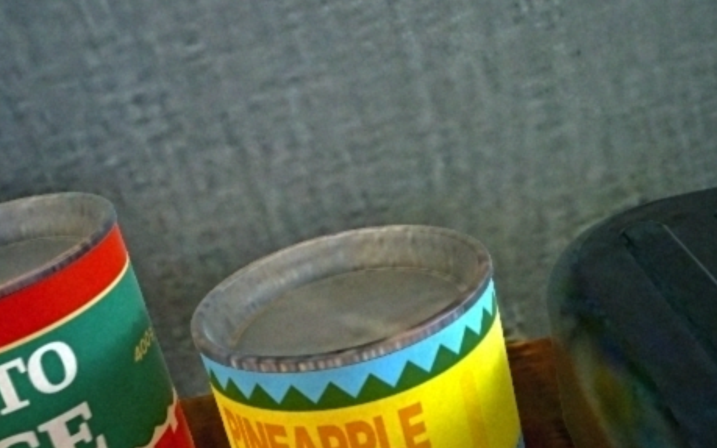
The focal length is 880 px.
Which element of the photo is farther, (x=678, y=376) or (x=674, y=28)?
(x=674, y=28)

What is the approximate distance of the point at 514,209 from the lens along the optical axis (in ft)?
0.82

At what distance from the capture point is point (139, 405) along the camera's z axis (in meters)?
0.20

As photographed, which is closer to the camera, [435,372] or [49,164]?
[435,372]

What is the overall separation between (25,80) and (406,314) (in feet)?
0.41

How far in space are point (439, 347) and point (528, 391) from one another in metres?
0.08

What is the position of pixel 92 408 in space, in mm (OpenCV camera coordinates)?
(-57, 40, 192)

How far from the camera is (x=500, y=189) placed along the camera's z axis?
0.25 metres

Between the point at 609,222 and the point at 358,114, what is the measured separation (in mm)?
73

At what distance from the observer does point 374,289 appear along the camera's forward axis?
0.21 metres

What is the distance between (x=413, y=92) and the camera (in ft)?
0.78

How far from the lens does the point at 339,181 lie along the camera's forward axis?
0.25 m

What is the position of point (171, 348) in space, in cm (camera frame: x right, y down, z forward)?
(-5.8, 3.9, 27.3)

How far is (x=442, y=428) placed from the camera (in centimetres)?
17.4

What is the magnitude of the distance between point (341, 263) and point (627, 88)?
90 mm

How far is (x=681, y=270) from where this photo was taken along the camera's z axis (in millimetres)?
193

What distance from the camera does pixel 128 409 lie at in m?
0.20

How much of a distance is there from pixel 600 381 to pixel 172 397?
10.6 cm

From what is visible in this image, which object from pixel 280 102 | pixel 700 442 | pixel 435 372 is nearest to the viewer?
pixel 700 442

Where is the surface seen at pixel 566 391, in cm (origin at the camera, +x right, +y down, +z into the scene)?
(4.9, 3.9, 20.8)

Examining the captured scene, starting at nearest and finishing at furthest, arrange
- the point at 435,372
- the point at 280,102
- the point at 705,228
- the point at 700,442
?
the point at 700,442 < the point at 435,372 < the point at 705,228 < the point at 280,102

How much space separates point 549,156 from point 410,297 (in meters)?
0.07

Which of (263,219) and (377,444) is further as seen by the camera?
(263,219)
